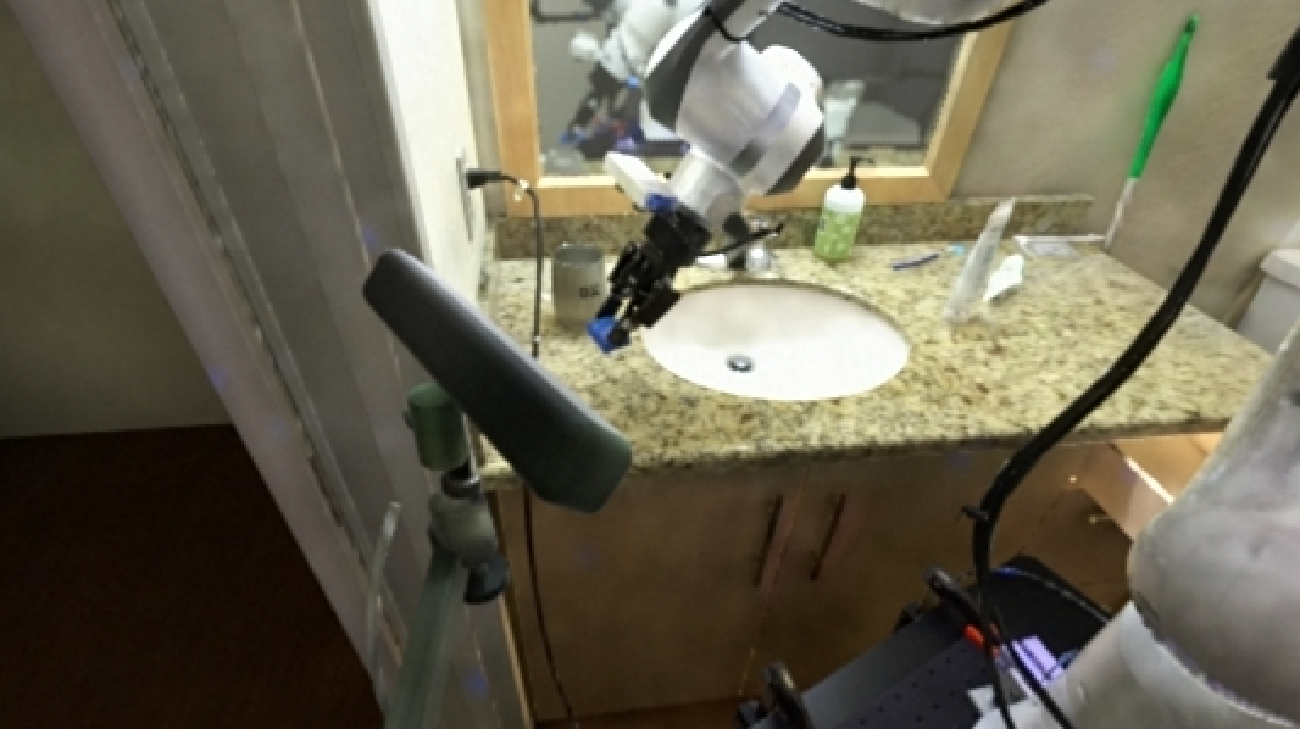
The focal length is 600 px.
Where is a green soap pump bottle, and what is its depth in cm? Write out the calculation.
Pixel: (847, 203)
Opposite edges: (828, 262), (846, 193)
Apparent span = sqrt((846 - 828)^2 + (262 - 193)^2) = 71 px
True span: about 12.6 cm
Depth = focal length * true span / apparent span = 600 * 12.6 / 71 = 106.5 cm
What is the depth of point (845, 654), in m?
1.18
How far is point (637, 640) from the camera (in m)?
1.05
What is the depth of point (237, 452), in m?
1.91
